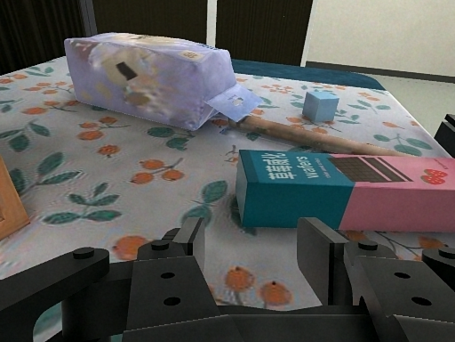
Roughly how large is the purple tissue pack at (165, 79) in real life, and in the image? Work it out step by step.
Real size ~ 27.9 cm
Edge pixels: (65, 54), (260, 103)
Size in the image = sqrt((260 - 65)**2 + (103 - 54)**2) = 201 px
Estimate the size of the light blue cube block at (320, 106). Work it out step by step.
Real size ~ 4.8 cm
Edge pixels: (304, 103), (335, 110)
Size in the image = sqrt((335 - 304)**2 + (110 - 103)**2) = 32 px
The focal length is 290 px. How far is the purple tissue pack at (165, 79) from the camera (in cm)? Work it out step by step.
Distance from the camera = focal length * real size / size in the image = 290 * 27.9 / 201 = 40.3 cm
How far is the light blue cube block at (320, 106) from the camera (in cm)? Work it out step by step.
Distance from the camera = focal length * real size / size in the image = 290 * 4.8 / 32 = 43.5 cm
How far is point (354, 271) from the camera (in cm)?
6.4
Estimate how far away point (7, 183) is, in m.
0.198
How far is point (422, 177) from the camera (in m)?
0.231
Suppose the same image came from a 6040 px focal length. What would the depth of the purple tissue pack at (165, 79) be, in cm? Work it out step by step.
Distance from the camera = focal length * real size / size in the image = 6040 * 27.9 / 201 = 838.4 cm
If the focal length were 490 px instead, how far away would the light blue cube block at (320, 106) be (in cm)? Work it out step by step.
Distance from the camera = focal length * real size / size in the image = 490 * 4.8 / 32 = 73.5 cm
